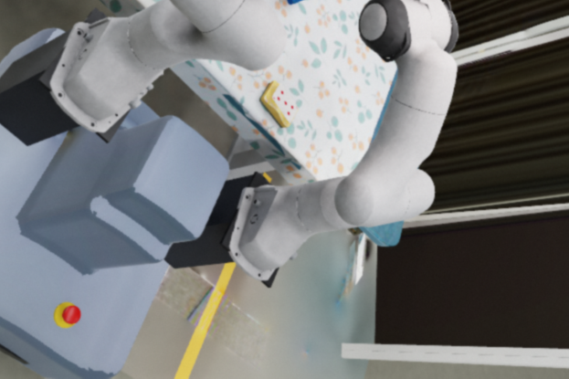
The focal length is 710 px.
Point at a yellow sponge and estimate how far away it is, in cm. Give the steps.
Pixel: (268, 91)
Edge pixels: (267, 85), (280, 126)
Size in the image = sqrt((280 - 267)**2 + (126 - 85)**2) = 43 px
Actual size ~ 10.2 cm
Distance from the camera = focal length * actual size / size in the image = 710 * 10.2 / 43 = 168.4 cm
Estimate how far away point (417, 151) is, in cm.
132.3
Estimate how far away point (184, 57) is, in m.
1.224
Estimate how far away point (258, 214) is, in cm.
154.7
